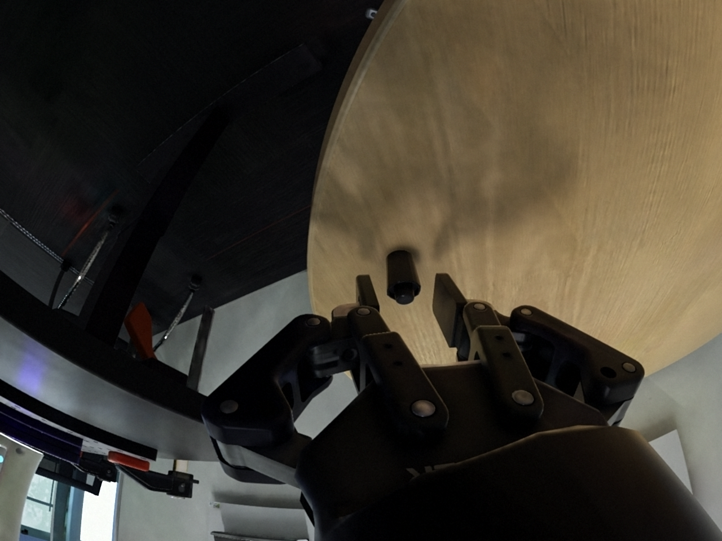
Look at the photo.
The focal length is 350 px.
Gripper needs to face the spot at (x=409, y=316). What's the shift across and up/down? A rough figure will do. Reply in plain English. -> Go 1 inch to the right and 2 inches down.
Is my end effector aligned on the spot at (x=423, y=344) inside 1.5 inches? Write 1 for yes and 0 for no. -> 0
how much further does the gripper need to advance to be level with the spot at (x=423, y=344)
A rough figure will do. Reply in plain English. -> Approximately 3 inches.
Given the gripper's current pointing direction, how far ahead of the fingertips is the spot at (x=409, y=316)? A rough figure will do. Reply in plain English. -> It's 2 inches.
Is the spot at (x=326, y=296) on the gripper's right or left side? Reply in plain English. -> Going by the photo, left.
